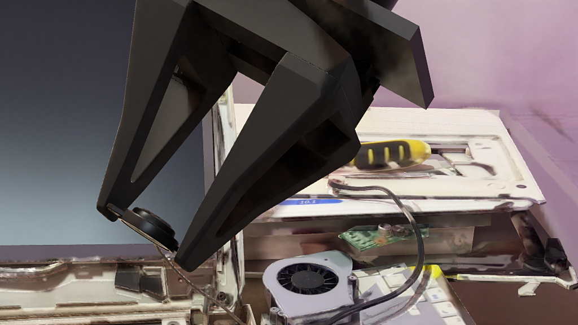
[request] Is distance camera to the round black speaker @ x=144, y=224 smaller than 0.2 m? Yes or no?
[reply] No
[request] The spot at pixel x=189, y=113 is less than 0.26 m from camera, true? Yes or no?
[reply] No
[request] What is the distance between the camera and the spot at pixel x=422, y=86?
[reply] The spot at pixel x=422, y=86 appears at a camera distance of 0.452 m.
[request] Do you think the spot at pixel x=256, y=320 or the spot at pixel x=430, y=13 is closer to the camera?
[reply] Comparing the spot at pixel x=256, y=320 with the spot at pixel x=430, y=13, the nearer to the camera is the spot at pixel x=256, y=320.
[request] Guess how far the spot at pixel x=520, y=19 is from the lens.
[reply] The distance from the camera to the spot at pixel x=520, y=19 is 0.894 m.
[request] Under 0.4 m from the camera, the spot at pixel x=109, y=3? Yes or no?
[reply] No
